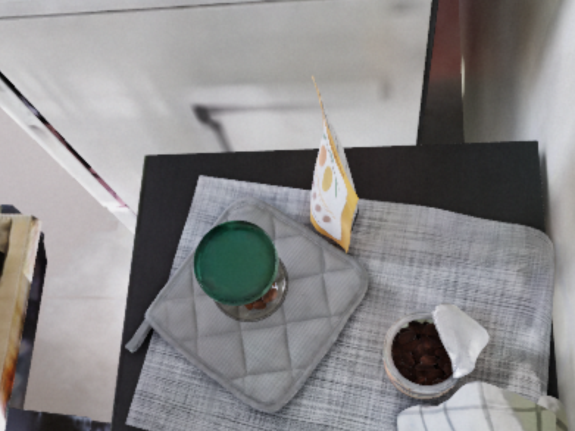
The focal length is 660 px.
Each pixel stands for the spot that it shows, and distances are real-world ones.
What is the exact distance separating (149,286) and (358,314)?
0.263 meters

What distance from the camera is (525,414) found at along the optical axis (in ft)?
2.105

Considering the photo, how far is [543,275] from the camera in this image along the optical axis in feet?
2.436

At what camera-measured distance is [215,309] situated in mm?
778

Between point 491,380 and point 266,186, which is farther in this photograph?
point 266,186

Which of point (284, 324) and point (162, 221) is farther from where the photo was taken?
point (162, 221)

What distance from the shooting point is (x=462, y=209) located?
798 mm

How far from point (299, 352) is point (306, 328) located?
0.028 metres

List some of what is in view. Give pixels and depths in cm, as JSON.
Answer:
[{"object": "round green lid", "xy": [231, 265], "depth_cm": 68.3}, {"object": "snack bag", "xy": [334, 208], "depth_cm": 70.3}, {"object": "open can", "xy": [455, 325], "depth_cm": 67.6}]

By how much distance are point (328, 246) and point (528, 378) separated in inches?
10.33

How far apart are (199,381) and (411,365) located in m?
0.246

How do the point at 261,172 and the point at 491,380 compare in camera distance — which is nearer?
the point at 491,380

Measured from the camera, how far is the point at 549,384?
0.713 metres

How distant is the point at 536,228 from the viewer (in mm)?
778

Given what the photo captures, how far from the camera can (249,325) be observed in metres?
0.765

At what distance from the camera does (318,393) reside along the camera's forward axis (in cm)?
73.9

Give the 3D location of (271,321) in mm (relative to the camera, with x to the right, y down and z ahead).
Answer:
(-19, 124, 765)

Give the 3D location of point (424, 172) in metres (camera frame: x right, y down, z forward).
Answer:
(0.167, -0.052, 0.822)
